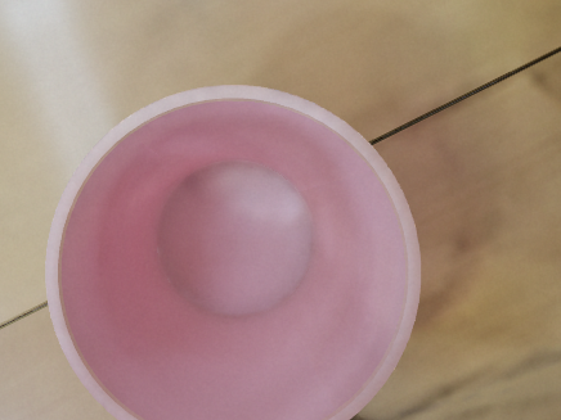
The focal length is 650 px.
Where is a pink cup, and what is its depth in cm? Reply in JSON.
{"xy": [174, 256], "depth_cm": 23.0}
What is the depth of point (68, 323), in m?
0.134
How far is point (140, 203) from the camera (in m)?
0.192
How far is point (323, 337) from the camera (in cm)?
17.1
